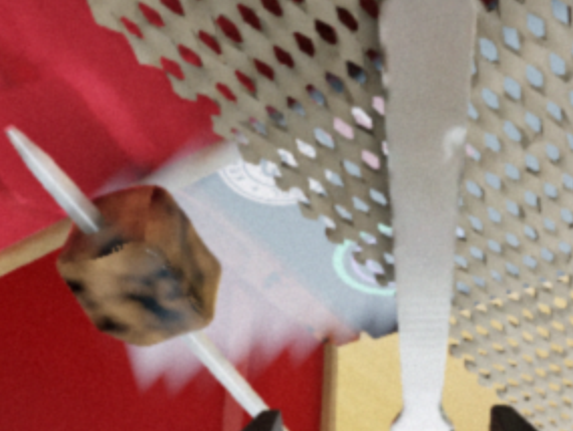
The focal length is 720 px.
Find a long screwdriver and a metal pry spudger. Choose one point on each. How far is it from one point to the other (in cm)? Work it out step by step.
Long screwdriver: at (145, 280), depth ≈ 9.9 cm
Metal pry spudger: at (439, 57), depth ≈ 8.2 cm
Difference in the image plane ≈ 4.8 cm
Depth difference = 9.9 - 8.2 = 1.7 cm
Distance = √(difference in the image plane² + depth difference²) = √(4.8² + 1.7²) = 5.1 cm
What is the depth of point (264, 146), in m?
0.096
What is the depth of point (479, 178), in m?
0.101
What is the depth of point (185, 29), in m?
0.082
